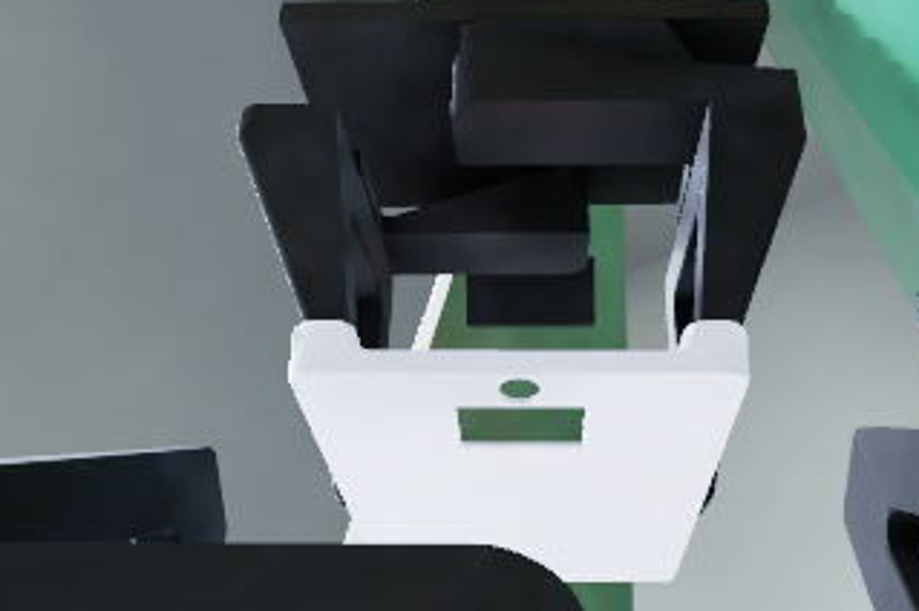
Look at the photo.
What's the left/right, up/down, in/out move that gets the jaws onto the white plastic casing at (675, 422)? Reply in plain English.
2.2 cm right, 0.3 cm up and 1.4 cm forward in the gripper frame.
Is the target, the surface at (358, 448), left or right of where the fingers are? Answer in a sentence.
It's left for the surface at (358, 448).
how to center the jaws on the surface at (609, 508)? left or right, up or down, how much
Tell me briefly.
1.4 cm right and 2.2 cm down, then it's aligned.
